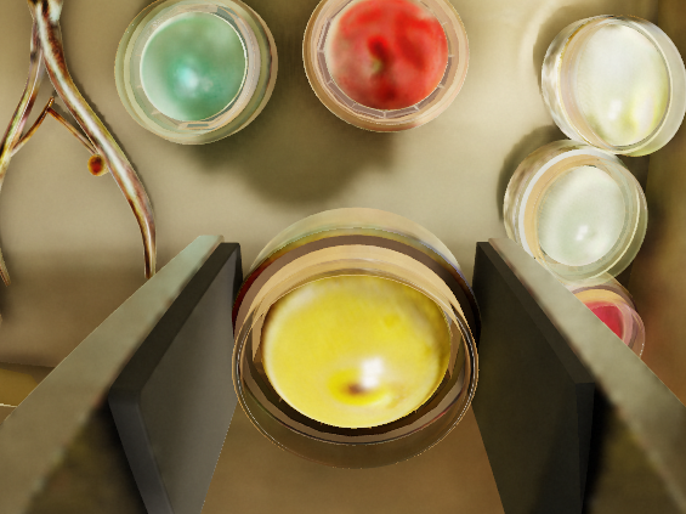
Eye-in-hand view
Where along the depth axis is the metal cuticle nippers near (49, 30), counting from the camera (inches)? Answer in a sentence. The distance from the camera to the metal cuticle nippers near (49, 30) comes out to 4.1 in.
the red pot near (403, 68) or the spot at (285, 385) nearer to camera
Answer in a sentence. Between the red pot near (403, 68) and the spot at (285, 385), the lens is nearest to the spot at (285, 385).
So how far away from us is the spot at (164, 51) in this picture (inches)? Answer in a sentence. The distance between the lens and the spot at (164, 51) is 3.8 in.
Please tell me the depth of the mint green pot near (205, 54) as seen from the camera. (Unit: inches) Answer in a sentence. From the viewpoint of this photo, the mint green pot near (205, 54) is 3.9 in away.
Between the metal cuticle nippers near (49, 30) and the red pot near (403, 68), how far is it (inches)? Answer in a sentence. A string stretched from the red pot near (403, 68) to the metal cuticle nippers near (49, 30) would measure 3.8 in.
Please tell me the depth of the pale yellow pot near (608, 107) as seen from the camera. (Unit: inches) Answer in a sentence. Measured from the camera, the pale yellow pot near (608, 107) is 3.9 in away.
